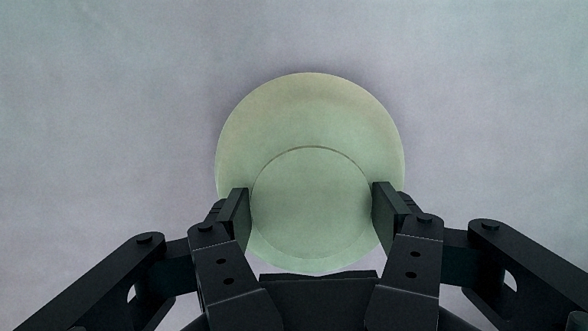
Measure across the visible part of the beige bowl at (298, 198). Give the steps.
True span ~ 10.4 cm
Opposite edges: (309, 72), (309, 272)
Apparent span = 272 - 72 = 200 px
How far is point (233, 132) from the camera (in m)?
0.169
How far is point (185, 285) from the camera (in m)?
0.109
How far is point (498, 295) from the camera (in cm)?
10.2
